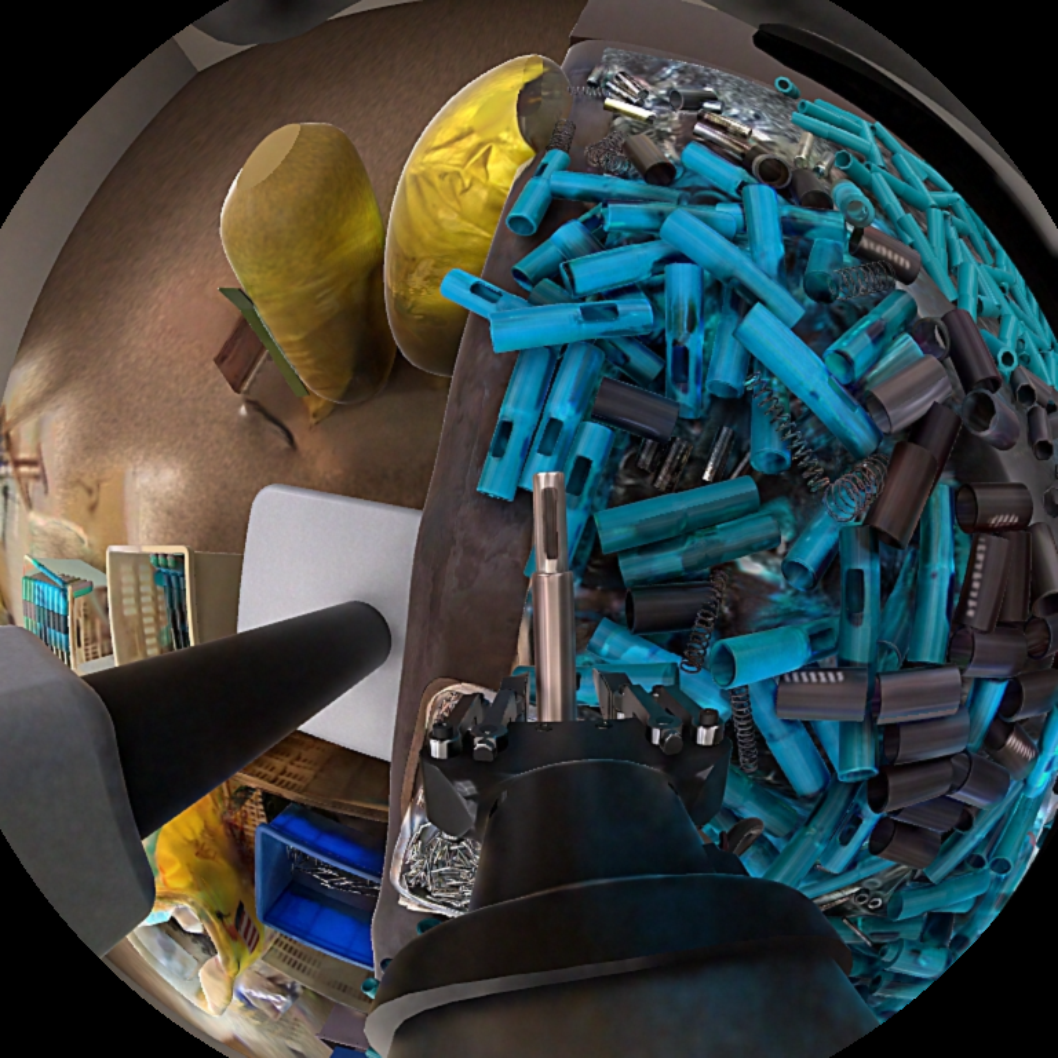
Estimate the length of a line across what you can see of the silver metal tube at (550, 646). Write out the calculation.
Actual size ≈ 2.1 cm
Edge pixels: (534, 647), (575, 645)
Size in pixels = √((575 − 534)² + (647 − 645)²) = 41 px
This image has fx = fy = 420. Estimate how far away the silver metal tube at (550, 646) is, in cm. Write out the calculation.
Distance = focal length × actual size / size in pixels = 420 × 2.1 / 41 = 21.5 cm
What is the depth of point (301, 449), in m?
0.950
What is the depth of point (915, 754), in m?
0.154
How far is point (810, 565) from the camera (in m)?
0.223
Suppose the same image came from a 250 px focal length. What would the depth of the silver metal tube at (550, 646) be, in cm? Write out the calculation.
Distance = focal length × actual size / size in pixels = 250 × 2.1 / 41 = 12.8 cm
